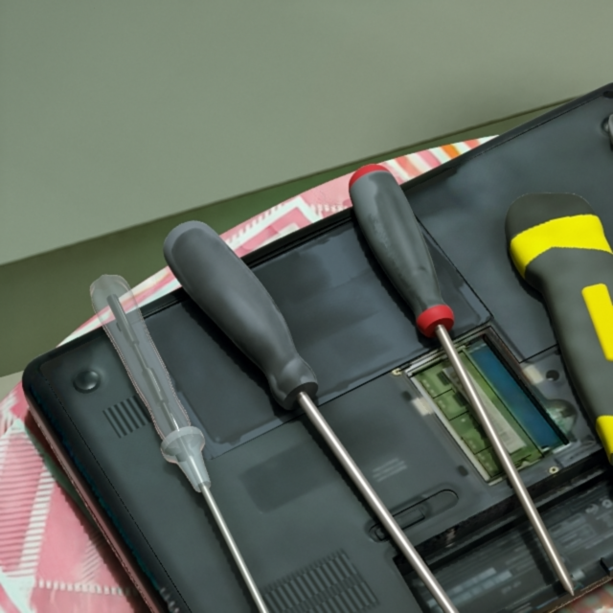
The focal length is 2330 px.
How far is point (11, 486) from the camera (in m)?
1.056
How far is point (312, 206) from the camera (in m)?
1.146
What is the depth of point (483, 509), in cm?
99.7
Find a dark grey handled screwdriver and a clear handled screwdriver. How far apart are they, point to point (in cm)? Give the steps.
Dark grey handled screwdriver: pixel (191, 249), depth ≈ 105.8 cm
Clear handled screwdriver: pixel (189, 445), depth ≈ 100.7 cm
Difference across the image ≈ 8.6 cm
Depth difference = 105.8 − 100.7 = 5.1 cm
Distance = √(difference across the image² + depth difference²) = √(8.6² + 5.1²) = 10.0 cm
